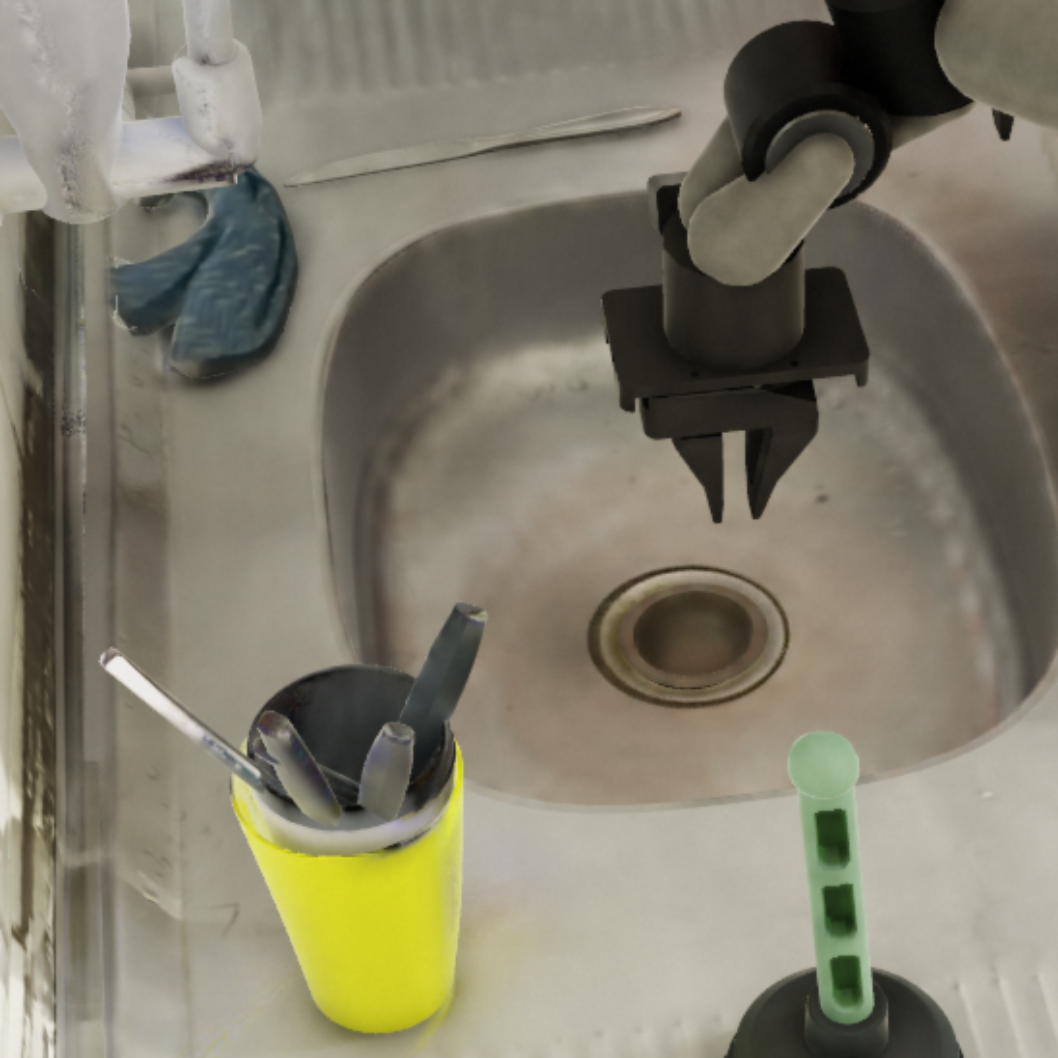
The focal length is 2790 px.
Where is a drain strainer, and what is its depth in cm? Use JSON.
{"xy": [667, 620], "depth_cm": 131.9}
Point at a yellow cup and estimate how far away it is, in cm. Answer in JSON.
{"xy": [346, 931], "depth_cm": 94.9}
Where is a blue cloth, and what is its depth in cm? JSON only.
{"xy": [246, 240], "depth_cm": 131.4}
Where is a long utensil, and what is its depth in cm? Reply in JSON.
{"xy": [280, 746], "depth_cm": 84.0}
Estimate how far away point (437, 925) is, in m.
0.966
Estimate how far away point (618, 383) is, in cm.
111.3
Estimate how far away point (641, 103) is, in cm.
141.4
